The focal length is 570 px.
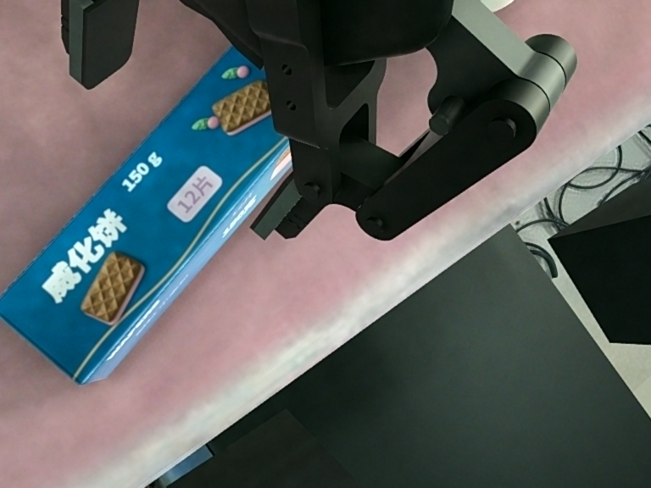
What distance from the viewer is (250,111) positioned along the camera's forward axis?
0.752ft

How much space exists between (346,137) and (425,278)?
15.8 cm

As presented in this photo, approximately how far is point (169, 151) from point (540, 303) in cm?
82.0

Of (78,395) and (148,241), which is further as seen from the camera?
(78,395)

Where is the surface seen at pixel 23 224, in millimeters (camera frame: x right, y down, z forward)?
(-141, -9, 258)

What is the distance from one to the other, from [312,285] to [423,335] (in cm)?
62.3

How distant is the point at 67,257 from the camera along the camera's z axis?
0.678 feet

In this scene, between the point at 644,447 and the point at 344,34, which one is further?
the point at 644,447

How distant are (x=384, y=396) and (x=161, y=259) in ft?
2.26

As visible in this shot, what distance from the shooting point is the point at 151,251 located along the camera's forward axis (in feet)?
0.70

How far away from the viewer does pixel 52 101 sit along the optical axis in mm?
268

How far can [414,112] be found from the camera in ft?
1.01

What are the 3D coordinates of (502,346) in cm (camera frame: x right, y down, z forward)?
(27.3, 16.0, 90.0)

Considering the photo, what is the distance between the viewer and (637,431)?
3.050ft

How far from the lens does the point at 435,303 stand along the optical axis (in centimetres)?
88.6

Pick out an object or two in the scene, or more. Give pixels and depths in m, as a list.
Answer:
- blue cookie box (125,239): 0.212 m

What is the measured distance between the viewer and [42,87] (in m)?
0.27

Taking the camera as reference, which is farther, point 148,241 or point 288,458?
point 288,458
